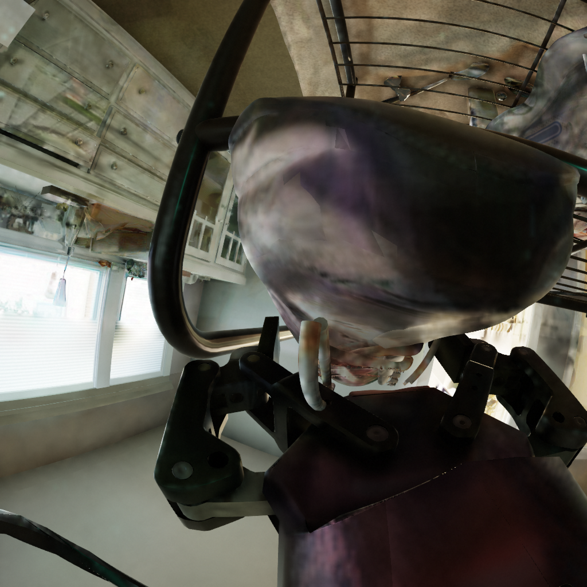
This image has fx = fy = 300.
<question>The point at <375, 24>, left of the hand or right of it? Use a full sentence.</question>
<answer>Measured against the claw, the point at <375, 24> lies right.</answer>
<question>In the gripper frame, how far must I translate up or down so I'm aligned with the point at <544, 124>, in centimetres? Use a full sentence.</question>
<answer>In the gripper frame, the vertical correction needed to align with the point at <544, 124> is 15.5 cm up.</answer>
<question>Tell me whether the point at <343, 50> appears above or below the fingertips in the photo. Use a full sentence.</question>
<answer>In the photo, the point at <343, 50> is above the fingertips.</answer>
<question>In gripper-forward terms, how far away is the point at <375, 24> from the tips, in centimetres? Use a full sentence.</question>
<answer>Along the gripper's pointing direction, the point at <375, 24> lies ahead of the fingertips by 22.0 cm.</answer>
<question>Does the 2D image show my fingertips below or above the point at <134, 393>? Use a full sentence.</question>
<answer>In the 2D image, the fingertips are above the point at <134, 393>.</answer>
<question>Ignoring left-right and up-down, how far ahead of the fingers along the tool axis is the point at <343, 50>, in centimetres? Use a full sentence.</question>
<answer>The point at <343, 50> lies ahead of the gripper tips, along the gripper axis, by 25.4 cm.</answer>
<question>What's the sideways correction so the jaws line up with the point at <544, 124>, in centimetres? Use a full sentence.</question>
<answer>Measured sideways from the fingers, the position of the point at <544, 124> is 18.2 cm to the right.</answer>
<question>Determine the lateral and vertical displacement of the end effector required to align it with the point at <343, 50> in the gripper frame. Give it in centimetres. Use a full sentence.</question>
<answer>The sideways and vertical offset from the gripper's axis to the point at <343, 50> is 3.3 cm to the right and 27.6 cm up.</answer>
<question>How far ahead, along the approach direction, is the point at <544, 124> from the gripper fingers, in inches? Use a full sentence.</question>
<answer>Along the gripper's pointing direction, the point at <544, 124> lies ahead of the fingertips by 2.1 in.</answer>
